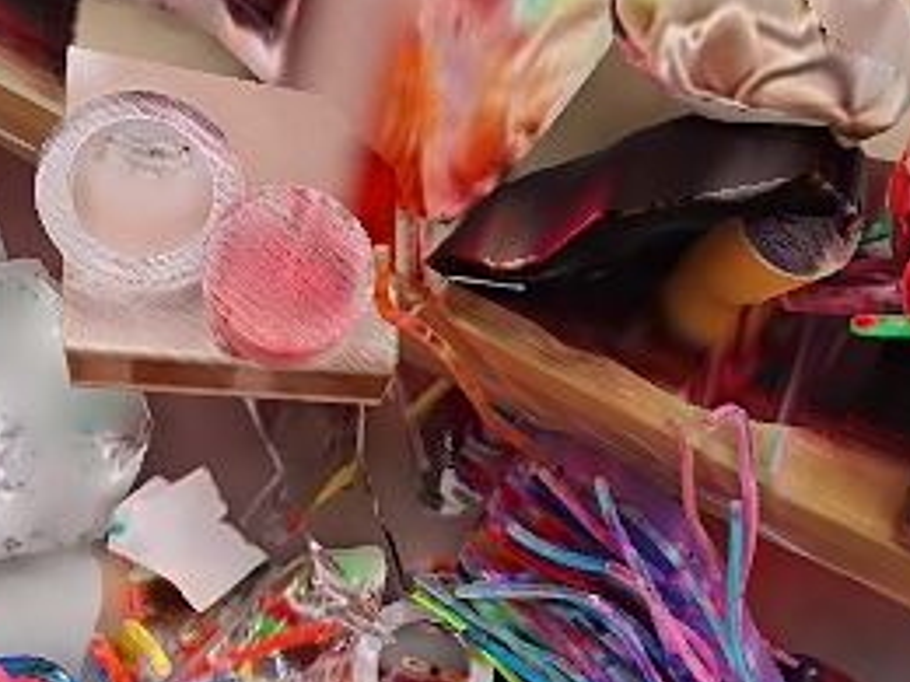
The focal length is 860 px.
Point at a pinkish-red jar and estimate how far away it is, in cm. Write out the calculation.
Pixel: (285, 257)
Edges: (224, 335), (349, 210)
Size in pixels = sqrt((349 - 224)**2 + (335 - 210)**2) = 177 px
Physical size ~ 6.3 cm
Depth = focal length * physical size / size in pixels = 860 * 6.3 / 177 = 30.6 cm
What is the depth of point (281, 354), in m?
0.303
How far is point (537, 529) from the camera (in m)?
0.473
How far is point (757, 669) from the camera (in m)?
0.479
